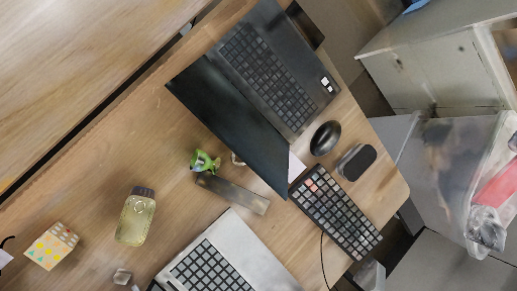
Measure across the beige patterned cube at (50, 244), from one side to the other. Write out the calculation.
True span: about 5.8 cm
Edges: (41, 235), (63, 257)
Apparent span = sqrt((63 - 41)^2 + (257 - 235)^2) = 31 px
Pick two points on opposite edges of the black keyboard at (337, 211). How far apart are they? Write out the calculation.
True span: about 11.9 cm
Edges: (320, 229), (350, 199)
Apparent span = sqrt((350 - 320)^2 + (229 - 199)^2) = 42 px
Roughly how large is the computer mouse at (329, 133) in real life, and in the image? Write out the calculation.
True span: about 11.0 cm
Edges: (311, 152), (340, 123)
Apparent span = sqrt((340 - 311)^2 + (152 - 123)^2) = 41 px
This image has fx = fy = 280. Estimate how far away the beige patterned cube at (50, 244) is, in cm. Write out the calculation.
Distance = focal length * true span / apparent span = 280 * 5.8 / 31 = 52.4 cm
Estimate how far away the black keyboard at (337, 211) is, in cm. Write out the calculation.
Distance = focal length * true span / apparent span = 280 * 11.9 / 42 = 79.3 cm
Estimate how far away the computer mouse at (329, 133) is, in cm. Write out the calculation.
Distance = focal length * true span / apparent span = 280 * 11.0 / 41 = 75.1 cm
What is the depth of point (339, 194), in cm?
77.4
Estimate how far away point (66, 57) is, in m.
0.522
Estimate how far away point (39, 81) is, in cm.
51.2
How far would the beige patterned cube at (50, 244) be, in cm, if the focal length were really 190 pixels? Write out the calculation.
Distance = focal length * true span / apparent span = 190 * 5.8 / 31 = 35.5 cm
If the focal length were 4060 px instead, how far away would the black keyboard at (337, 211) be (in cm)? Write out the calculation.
Distance = focal length * true span / apparent span = 4060 * 11.9 / 42 = 1150.3 cm
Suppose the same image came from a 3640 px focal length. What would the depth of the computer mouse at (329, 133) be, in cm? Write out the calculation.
Distance = focal length * true span / apparent span = 3640 * 11.0 / 41 = 976.6 cm
